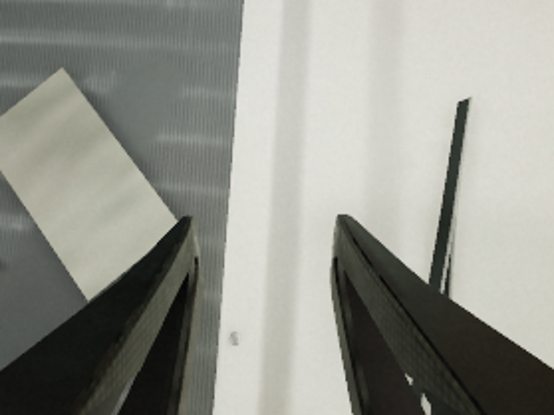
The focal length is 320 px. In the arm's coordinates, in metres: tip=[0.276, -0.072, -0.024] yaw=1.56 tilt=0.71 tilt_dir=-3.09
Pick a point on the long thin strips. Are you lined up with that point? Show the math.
Long thin strips: at (447, 253)
Spot straight below the gripper: (266, 223)
Error right in the image ≈ 0.069 m
Error up in the image ≈ -0.011 m
Image right, in the arm's axes = (cos(yaw), sin(yaw)) = (cos(1.56), sin(1.56)) = (0.011, 1.000)
Image up, in the arm's axes = (-sin(yaw), cos(yaw)) = (-1.000, 0.011)
Move = error right · image right + error up · image up = 0.069 · (0.011, 1.000) + (-0.011) · (-1.000, 0.011) = (0.012, 0.069) m
Target = tip + move = (0.276, -0.072) + (0.012, 0.069) = (0.288, -0.003) m
Length of the move = √(0.012² + 0.069²) = 0.070 m
Lined up (within 0.02 m)? 0.070 ≥ 0.02, so no
